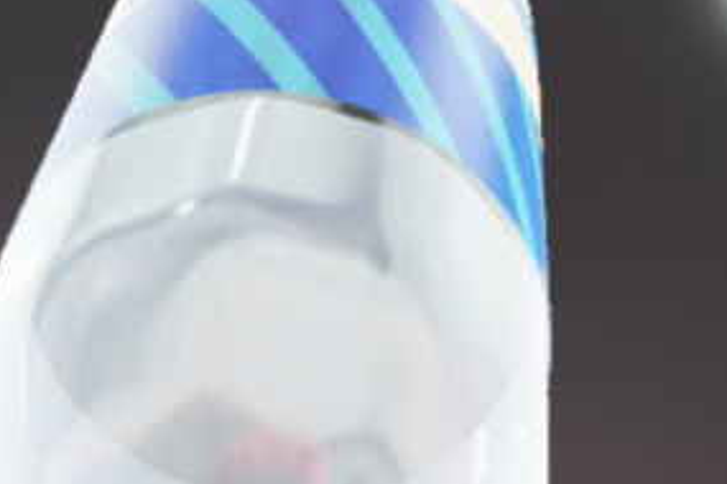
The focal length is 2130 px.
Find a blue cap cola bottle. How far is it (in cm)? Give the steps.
Location: (269, 154)
Opposite edges: (10, 234), (545, 234)
Size in the image = 545 - 10 = 535 px
Real size ≈ 5.9 cm
Depth = focal length · real size / size in the image = 2130 · 5.9 / 535 = 23.5 cm
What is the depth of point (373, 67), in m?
0.243
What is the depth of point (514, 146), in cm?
25.7
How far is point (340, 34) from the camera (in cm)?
24.9
